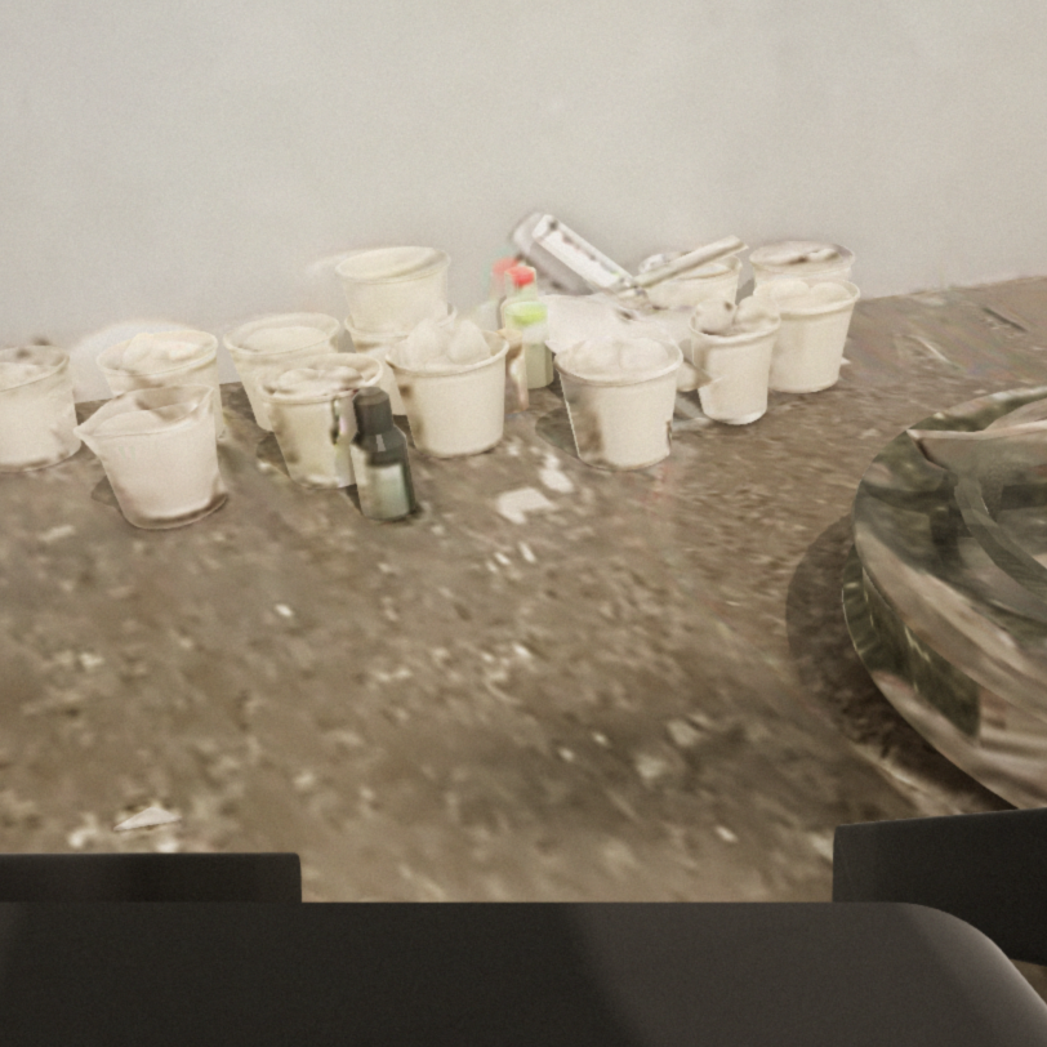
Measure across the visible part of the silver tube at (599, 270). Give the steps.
True size ≈ 7.9 cm
Endpoints: (538, 224), (650, 309)
Size in pixels = √((650 - 538)² + (309 - 224)²) = 141 px
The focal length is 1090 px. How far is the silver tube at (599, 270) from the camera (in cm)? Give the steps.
Distance = focal length × true size / size in pixels = 1090 × 7.9 / 141 = 61.1 cm
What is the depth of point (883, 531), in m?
0.34
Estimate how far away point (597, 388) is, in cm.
48.3
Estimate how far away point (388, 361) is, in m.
0.52
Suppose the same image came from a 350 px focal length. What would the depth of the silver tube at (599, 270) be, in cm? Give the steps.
Distance = focal length × true size / size in pixels = 350 × 7.9 / 141 = 19.6 cm
